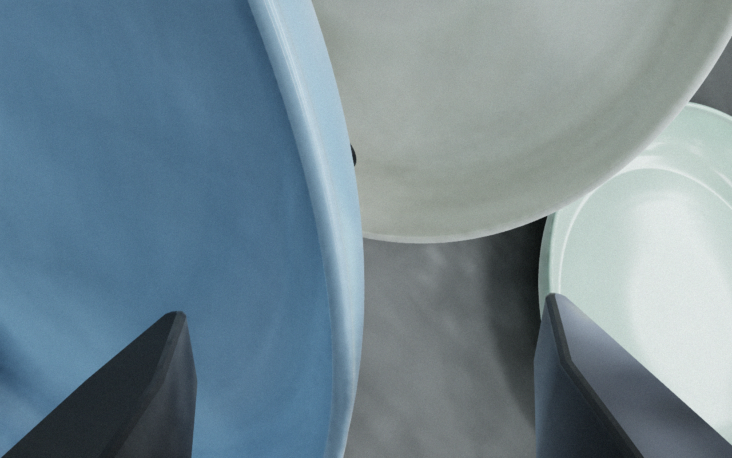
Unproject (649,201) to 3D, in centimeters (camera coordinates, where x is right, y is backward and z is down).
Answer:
(13.9, -33.0, -1.3)

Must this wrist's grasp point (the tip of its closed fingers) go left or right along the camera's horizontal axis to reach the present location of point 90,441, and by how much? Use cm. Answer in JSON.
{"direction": "left", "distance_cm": 2.3}

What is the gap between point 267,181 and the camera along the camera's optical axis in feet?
0.333

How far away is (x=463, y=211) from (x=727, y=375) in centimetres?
20.0

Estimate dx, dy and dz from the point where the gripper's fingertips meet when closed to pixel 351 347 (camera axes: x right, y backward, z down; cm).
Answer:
(-0.2, 0.7, 0.0)

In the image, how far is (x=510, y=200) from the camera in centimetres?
20.1

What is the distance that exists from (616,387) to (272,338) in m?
0.070

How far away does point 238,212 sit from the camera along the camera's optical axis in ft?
0.354

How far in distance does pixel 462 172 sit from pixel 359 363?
141mm

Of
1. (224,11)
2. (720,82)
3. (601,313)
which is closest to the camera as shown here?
(224,11)

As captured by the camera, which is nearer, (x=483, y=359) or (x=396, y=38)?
(x=396, y=38)

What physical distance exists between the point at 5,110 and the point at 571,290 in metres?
0.238

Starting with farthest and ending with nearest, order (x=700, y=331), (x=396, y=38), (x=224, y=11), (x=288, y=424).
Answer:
1. (x=700, y=331)
2. (x=396, y=38)
3. (x=288, y=424)
4. (x=224, y=11)

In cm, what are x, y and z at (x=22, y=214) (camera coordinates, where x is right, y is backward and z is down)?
(-7.3, -14.3, -0.3)

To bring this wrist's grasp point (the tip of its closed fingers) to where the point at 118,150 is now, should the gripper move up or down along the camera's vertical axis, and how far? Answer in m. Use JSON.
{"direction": "up", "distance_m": 0.027}

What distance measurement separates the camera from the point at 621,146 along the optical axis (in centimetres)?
17.5

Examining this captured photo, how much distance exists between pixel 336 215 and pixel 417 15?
15.2 cm

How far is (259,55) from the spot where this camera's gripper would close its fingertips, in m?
0.041

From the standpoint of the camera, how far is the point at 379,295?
0.866ft

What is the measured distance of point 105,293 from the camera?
0.140 metres

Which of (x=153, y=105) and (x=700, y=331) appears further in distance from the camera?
(x=700, y=331)

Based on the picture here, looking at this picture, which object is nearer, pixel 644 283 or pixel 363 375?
pixel 363 375

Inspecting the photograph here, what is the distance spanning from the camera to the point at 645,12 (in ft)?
0.572

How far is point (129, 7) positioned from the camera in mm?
98

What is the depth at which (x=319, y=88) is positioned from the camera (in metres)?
0.065

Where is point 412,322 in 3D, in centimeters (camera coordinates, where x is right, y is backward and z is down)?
(1.8, -26.7, 3.7)

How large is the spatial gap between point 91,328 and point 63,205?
0.105 feet
